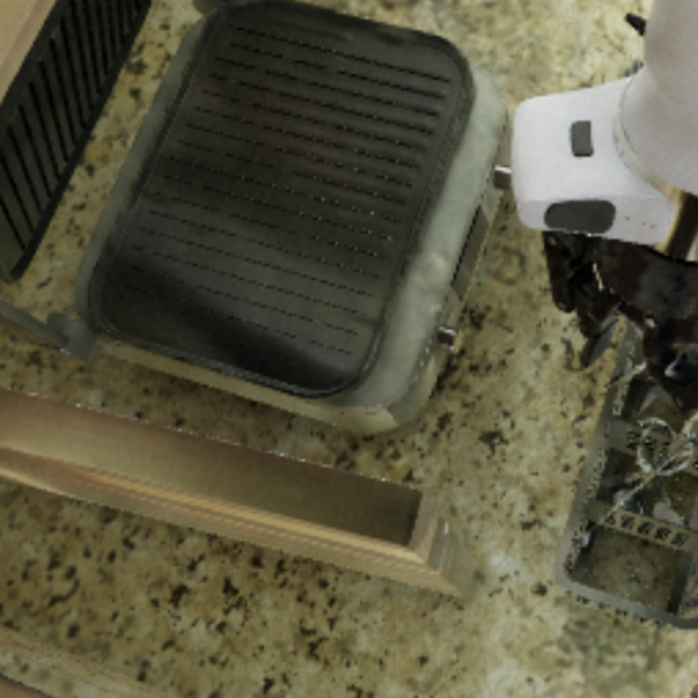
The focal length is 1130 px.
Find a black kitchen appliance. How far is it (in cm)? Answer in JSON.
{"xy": [298, 138], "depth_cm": 83.7}
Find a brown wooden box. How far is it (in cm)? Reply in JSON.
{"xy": [89, 454], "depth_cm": 52.8}
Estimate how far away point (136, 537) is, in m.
0.845
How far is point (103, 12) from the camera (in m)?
0.766
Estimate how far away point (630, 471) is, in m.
0.834
